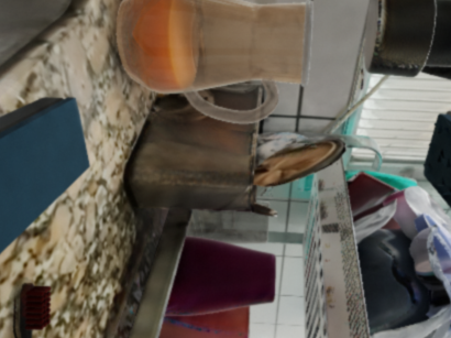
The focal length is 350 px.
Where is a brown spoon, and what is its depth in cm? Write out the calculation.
Pixel: (297, 164)
Opposite edges: (254, 178), (344, 142)
Size in pixels = √((344 − 254)² + (178 − 142)²) = 97 px
True size ≈ 9.4 cm
Depth = focal length × true size ÷ size in pixels = 350 × 9.4 ÷ 97 = 33.9 cm
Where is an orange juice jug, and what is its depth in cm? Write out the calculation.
Pixel: (215, 32)
Opposite edges: (116, 41), (309, 66)
Size in pixels = √((309 − 116)² + (66 − 41)²) = 195 px
True size ≈ 17.3 cm
Depth = focal length × true size ÷ size in pixels = 350 × 17.3 ÷ 195 = 31.1 cm
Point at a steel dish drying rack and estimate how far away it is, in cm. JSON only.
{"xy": [337, 222], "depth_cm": 41.7}
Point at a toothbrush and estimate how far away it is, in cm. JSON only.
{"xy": [29, 301], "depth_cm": 20.6}
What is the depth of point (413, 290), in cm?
40.2
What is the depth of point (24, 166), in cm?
7.1
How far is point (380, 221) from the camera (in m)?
0.45
